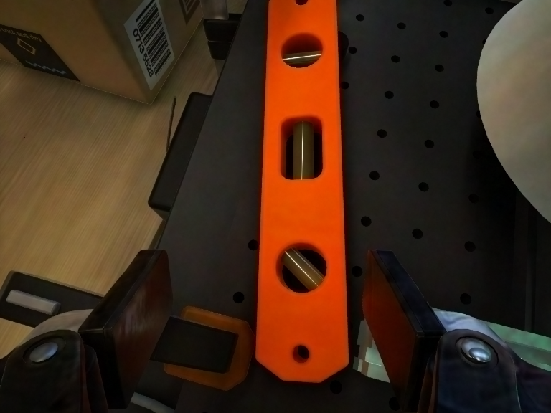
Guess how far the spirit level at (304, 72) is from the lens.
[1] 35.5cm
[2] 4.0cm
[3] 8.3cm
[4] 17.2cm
4
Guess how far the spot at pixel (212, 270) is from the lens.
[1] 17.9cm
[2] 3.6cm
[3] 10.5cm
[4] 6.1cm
1
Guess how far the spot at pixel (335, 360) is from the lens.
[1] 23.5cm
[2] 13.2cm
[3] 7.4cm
2
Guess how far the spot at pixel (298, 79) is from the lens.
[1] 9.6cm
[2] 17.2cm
2
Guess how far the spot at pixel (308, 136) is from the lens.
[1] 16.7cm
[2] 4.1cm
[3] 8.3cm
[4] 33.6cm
1
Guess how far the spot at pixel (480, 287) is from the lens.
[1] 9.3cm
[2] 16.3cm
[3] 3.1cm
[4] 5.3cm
2
